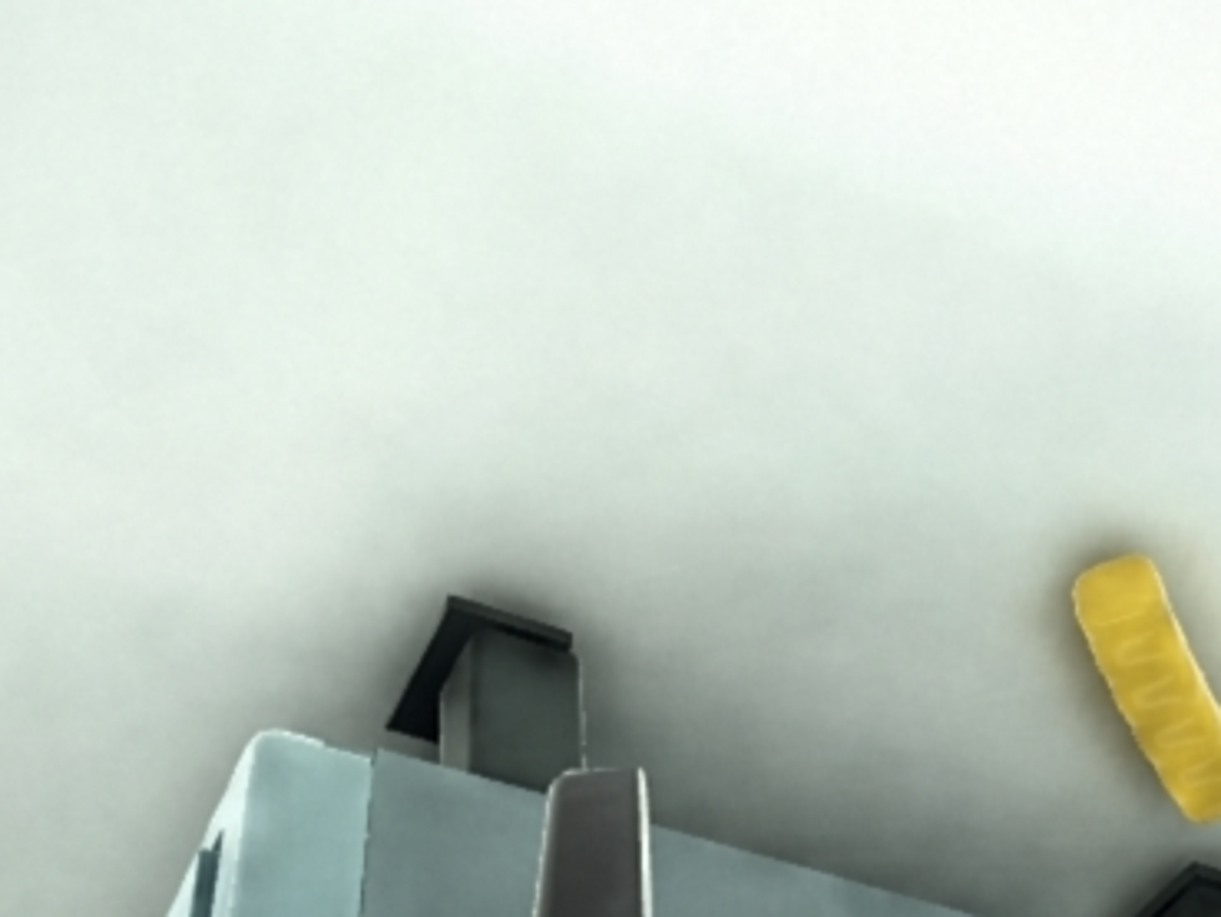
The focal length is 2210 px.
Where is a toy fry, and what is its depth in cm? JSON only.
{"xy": [1169, 729], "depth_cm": 32.3}
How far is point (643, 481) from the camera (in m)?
0.300
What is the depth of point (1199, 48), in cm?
25.4
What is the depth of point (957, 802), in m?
0.351
